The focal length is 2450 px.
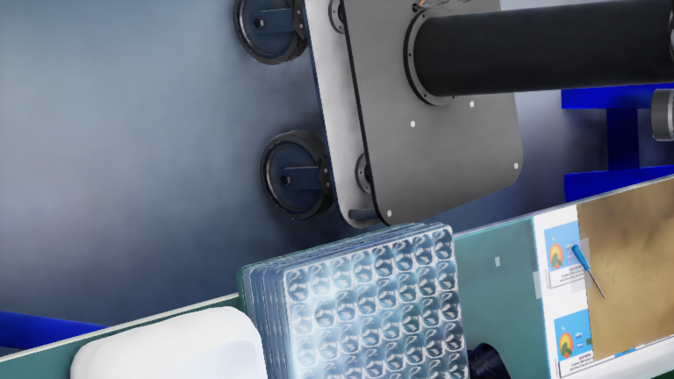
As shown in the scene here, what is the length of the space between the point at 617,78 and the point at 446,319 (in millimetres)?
761

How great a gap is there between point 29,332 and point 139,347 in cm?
72.6

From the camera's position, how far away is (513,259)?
14.076 feet

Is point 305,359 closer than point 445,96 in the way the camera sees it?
Yes

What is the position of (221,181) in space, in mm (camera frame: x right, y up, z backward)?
(-230, 17, -4895)

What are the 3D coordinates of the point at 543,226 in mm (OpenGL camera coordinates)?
(367, -66, -4359)

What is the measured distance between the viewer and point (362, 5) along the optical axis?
4659 mm

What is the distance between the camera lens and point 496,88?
468.0 cm

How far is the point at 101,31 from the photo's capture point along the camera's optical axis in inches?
183.19

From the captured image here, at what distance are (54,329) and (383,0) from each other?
1006mm

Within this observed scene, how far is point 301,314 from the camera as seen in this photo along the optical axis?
369.8 cm

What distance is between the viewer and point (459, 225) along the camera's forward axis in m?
5.48

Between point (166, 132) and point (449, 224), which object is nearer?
point (166, 132)

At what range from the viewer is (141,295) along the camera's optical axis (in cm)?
471.8

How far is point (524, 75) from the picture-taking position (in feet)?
15.12

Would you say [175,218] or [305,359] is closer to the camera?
[305,359]

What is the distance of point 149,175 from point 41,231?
0.30 metres
